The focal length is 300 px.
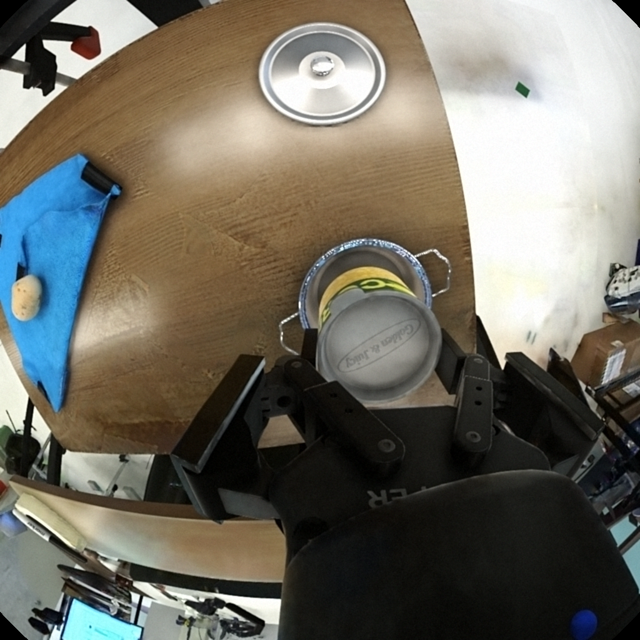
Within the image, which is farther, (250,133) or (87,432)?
(87,432)

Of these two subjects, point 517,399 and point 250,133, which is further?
point 250,133

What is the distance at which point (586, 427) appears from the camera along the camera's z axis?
6.8cm

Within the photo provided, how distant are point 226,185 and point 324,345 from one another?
0.498 ft

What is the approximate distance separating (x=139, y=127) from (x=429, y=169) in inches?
9.73

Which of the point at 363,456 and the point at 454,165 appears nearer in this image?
the point at 363,456

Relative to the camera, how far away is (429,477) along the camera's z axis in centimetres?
6.7

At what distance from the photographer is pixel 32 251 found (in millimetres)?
216

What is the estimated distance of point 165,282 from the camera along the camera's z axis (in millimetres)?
240

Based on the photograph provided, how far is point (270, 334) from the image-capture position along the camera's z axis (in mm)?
258

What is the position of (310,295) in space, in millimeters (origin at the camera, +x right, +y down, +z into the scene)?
(-7, -19, 240)

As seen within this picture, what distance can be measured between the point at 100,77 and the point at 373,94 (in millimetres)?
257

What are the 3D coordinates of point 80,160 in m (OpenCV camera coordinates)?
(-0.221, -0.147, 0.185)

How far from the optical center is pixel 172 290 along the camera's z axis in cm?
24.3

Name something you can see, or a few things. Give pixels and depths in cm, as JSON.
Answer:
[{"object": "silver pot lid", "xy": [325, 54], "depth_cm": 16.5}, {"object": "beige potato", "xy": [28, 295], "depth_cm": 20.6}]

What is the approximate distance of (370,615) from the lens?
0.02 m

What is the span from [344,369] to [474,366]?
70 millimetres

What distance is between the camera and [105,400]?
11.57 inches
